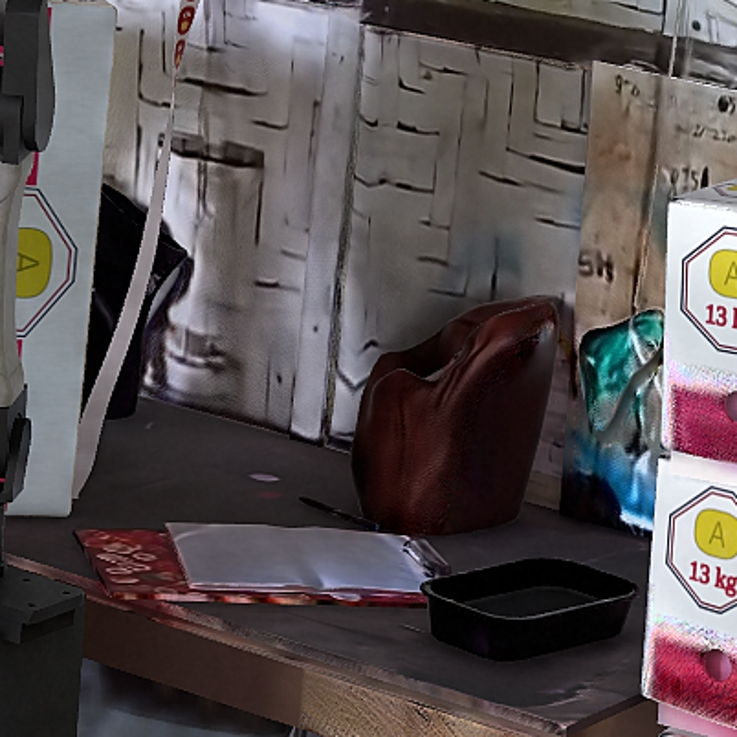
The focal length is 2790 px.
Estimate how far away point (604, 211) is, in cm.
296.7
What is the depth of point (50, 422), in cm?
279.2
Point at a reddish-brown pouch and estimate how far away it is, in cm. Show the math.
Pixel: (470, 409)
Edges: (363, 392), (542, 428)
Size in pixels = sqrt((542 - 363)^2 + (428 - 392)^2) = 183 px
Physical size ≈ 19.5 cm
Distance from the camera = focal length * physical size / size in pixels = 2790 * 19.5 / 183 = 297.3 cm
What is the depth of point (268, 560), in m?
2.715
